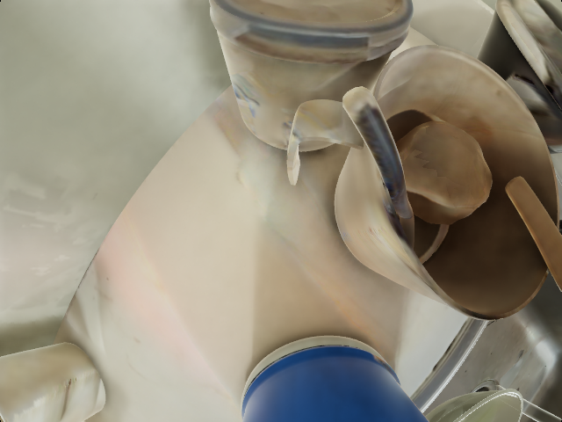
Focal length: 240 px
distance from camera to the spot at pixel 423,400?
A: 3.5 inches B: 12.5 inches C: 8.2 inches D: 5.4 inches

D: 5.4 inches

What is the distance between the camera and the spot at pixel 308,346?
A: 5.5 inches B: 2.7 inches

A: 5.5 inches

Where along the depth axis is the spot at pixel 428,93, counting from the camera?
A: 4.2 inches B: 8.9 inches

A: 4.2 inches

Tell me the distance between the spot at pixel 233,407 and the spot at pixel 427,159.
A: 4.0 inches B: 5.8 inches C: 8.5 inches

C: 8.5 inches

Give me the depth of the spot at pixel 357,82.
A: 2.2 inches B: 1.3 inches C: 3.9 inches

C: 3.9 inches

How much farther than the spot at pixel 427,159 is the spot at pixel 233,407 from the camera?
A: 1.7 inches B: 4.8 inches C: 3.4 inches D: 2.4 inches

A: 1.7 inches

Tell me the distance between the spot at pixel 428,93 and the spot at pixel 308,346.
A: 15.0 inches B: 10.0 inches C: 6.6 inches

C: 6.6 inches

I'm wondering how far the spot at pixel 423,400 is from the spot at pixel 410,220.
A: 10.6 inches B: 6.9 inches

B: 6.9 inches

